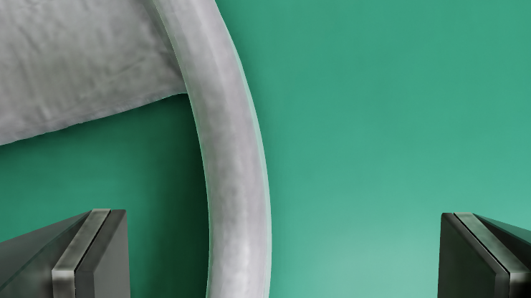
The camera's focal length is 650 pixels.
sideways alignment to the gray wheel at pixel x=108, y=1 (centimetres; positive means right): -4.4
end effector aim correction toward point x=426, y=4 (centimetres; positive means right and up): [+4.5, +4.0]
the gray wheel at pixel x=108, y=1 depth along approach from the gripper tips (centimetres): 8.8
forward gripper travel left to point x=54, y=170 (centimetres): 8.5
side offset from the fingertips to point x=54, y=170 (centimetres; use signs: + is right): -5.9
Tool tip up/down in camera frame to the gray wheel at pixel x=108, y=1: up
